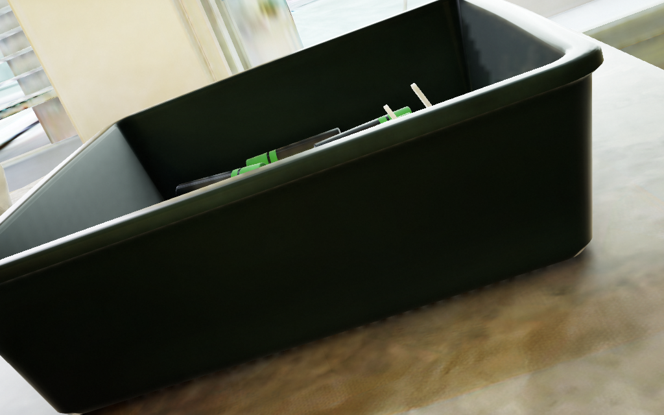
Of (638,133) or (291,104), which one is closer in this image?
(638,133)

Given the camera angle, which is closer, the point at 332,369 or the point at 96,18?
the point at 332,369

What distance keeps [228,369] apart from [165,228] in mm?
48

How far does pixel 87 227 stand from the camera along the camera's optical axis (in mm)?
255

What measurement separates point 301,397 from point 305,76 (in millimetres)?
178

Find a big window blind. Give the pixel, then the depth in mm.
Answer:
(10, 106), 666 mm

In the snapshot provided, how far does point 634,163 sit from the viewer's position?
219mm

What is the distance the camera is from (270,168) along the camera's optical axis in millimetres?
159

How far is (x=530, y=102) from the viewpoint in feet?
0.511

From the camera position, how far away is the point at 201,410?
0.586ft

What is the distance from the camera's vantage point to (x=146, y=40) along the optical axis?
1.977 ft

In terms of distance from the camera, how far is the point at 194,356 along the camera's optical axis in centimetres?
18.7

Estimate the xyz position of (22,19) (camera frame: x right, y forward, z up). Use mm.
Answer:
(-256, 598, 155)

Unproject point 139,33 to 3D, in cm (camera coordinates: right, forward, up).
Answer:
(-16.0, 60.0, 14.5)

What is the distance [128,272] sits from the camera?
17.1 cm

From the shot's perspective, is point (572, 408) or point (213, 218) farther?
point (213, 218)

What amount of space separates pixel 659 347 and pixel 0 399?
190 mm
